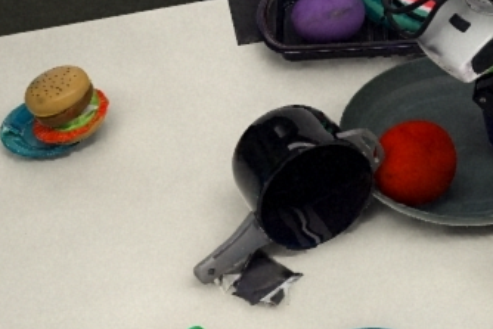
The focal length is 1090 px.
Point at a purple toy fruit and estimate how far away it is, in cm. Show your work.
Position in the image: (344, 14)
Edges: (290, 14), (364, 14)
Apparent size = 364 - 290 = 74 px
Actual size ≈ 8.2 cm
Depth = focal length * actual size / apparent size = 1090 * 8.2 / 74 = 120.8 cm
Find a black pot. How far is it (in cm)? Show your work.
Position in the image: (331, 165)
Edges: (237, 188), (349, 227)
Apparent size = sqrt((349 - 237)^2 + (227 - 188)^2) = 119 px
Actual size ≈ 11.1 cm
Depth = focal length * actual size / apparent size = 1090 * 11.1 / 119 = 101.7 cm
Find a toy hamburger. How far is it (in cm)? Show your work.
Position in the image: (76, 98)
Edges: (37, 76), (87, 136)
Apparent size = sqrt((87 - 37)^2 + (136 - 76)^2) = 78 px
Actual size ≈ 7.9 cm
Depth = focal length * actual size / apparent size = 1090 * 7.9 / 78 = 110.4 cm
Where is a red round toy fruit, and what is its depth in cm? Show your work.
Position in the image: (422, 165)
Edges: (414, 120), (414, 205)
Apparent size = 205 - 120 = 85 px
Actual size ≈ 7.9 cm
Depth = focal length * actual size / apparent size = 1090 * 7.9 / 85 = 101.3 cm
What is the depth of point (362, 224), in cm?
103.7
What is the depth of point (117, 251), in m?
1.020
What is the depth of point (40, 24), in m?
2.685
